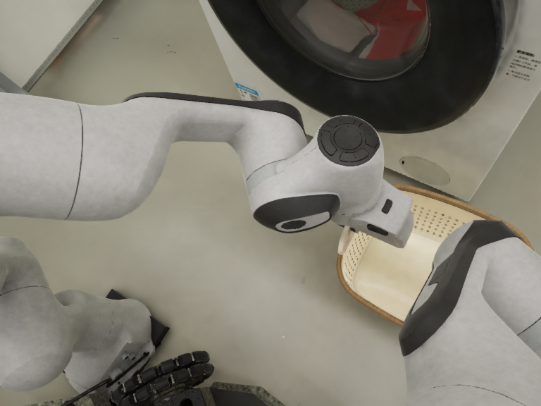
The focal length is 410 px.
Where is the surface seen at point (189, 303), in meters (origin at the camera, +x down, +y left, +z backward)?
(0.233, 0.189, -0.960)

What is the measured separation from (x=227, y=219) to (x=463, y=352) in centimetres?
79.8

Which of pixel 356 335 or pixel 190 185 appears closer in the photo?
pixel 356 335

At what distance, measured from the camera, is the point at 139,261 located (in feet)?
3.361

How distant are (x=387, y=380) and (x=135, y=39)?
3.982ft

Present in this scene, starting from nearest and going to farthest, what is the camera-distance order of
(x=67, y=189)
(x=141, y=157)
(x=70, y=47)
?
(x=67, y=189) → (x=141, y=157) → (x=70, y=47)

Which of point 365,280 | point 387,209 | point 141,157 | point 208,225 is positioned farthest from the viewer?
point 208,225

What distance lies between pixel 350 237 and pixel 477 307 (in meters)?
0.450

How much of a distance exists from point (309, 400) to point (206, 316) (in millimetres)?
287

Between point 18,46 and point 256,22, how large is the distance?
829mm

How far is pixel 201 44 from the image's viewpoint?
4.152 feet

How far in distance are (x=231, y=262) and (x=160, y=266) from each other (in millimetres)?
178

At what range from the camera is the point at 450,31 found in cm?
48.6

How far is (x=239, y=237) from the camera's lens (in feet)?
3.281

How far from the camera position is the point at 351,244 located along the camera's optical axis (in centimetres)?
76.1

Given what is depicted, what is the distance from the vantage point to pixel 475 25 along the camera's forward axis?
45.1cm

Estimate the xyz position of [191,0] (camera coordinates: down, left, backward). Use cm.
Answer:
(-66.2, 25.7, -134.9)

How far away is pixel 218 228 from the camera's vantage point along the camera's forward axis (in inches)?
40.12

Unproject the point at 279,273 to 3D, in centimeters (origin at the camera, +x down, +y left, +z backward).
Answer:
(16.1, -2.0, -94.8)

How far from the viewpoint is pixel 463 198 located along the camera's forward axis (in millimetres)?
891

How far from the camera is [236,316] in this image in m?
0.928

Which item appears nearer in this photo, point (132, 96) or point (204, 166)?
point (132, 96)

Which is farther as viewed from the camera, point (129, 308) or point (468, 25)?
point (129, 308)
